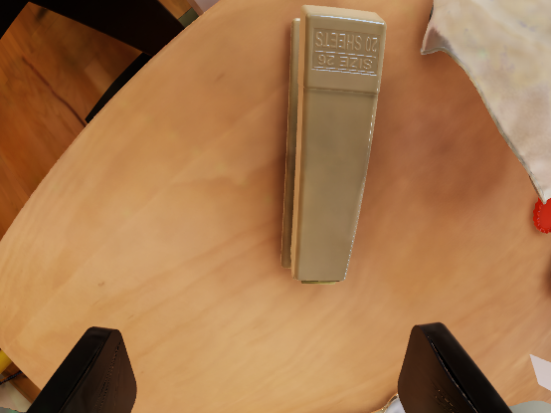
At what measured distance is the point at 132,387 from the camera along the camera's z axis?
6.4 cm

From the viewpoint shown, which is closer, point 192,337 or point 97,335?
point 97,335

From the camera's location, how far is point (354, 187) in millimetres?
136

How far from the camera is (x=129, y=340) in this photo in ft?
0.694

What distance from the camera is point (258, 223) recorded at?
0.189m

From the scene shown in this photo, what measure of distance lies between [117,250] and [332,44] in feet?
0.563

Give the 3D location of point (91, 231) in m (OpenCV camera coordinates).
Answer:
(-0.118, 0.017, 0.190)

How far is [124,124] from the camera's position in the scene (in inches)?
6.82

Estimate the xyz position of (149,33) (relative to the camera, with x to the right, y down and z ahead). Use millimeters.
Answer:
(-250, -345, 563)

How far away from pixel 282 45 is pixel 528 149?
0.439 ft

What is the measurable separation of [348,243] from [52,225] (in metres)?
0.190

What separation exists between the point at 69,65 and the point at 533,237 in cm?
115.8

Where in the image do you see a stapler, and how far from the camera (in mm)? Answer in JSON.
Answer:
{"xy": [333, 55], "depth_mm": 113}

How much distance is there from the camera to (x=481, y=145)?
6.99 inches

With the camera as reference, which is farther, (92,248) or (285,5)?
(92,248)

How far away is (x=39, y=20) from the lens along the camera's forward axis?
2.572 ft

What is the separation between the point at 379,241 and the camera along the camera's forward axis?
7.57 inches

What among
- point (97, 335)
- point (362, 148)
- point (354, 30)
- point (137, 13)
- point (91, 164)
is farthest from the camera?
point (137, 13)
